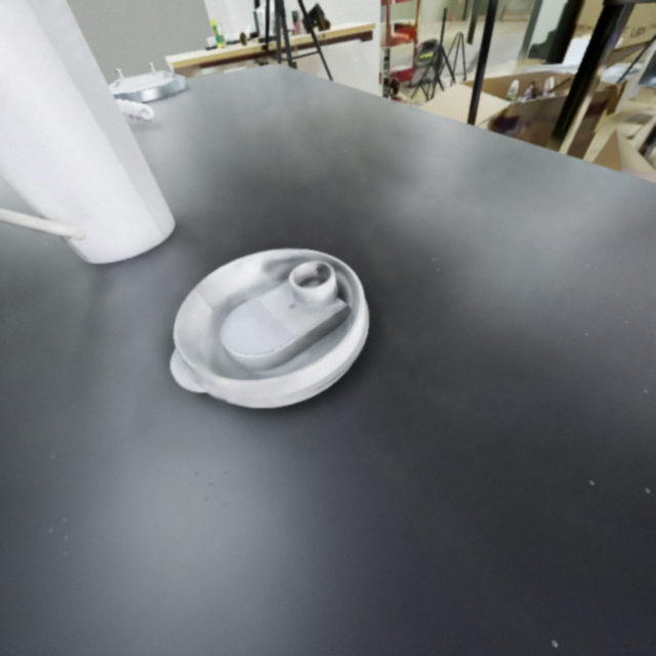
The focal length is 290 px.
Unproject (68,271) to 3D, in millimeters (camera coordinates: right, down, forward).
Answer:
(-184, -40, 208)

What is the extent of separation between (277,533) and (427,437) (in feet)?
0.196

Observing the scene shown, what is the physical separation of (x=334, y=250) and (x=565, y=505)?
160 mm

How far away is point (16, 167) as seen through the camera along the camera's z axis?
0.515 feet

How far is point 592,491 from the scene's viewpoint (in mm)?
91

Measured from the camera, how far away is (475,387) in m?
0.118

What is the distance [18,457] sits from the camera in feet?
0.388

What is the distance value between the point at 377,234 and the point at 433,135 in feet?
0.639

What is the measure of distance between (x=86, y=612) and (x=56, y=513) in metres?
0.036

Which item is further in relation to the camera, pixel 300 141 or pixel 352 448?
pixel 300 141

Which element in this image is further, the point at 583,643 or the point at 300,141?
the point at 300,141

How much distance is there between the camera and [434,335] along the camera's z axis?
13.7 cm

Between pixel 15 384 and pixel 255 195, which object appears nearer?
pixel 15 384

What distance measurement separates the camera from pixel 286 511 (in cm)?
9.6

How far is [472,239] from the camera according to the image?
0.601 ft

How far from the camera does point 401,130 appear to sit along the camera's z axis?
1.085 feet

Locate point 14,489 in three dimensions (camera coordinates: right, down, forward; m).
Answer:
(-0.117, 0.060, 0.110)
